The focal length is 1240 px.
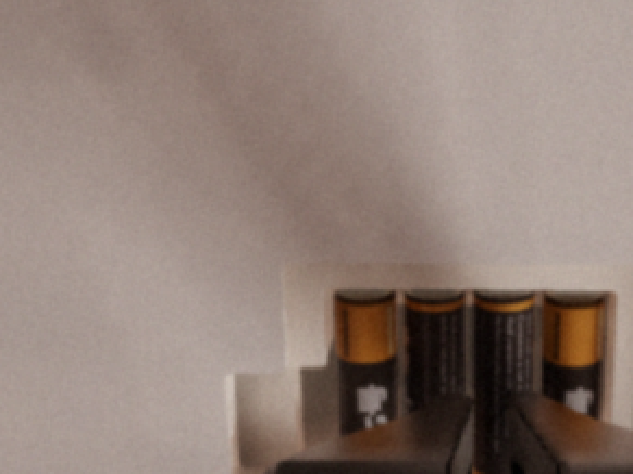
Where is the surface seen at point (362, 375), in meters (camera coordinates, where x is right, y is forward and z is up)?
(0.008, 0.203, -0.023)

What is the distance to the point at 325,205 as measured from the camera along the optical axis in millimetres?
190

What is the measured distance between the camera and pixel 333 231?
7.53 inches

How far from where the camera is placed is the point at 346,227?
191 mm

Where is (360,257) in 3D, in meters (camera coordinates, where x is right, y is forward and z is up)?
(0.007, 0.192, -0.003)

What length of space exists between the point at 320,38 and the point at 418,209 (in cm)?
3.0

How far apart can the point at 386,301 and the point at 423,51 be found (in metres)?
0.043

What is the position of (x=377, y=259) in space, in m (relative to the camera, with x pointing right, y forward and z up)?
(0.009, 0.192, -0.004)

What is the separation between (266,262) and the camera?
194 mm

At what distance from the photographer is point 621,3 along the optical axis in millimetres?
174

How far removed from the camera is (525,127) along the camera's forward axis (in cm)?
18.2

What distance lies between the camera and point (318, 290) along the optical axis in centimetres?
19.8

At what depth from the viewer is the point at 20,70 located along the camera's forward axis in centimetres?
18.9

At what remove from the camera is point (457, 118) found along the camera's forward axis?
183 millimetres

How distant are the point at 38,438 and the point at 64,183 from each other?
0.045m

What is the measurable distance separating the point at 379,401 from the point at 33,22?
0.080 m

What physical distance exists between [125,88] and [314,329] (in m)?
0.048
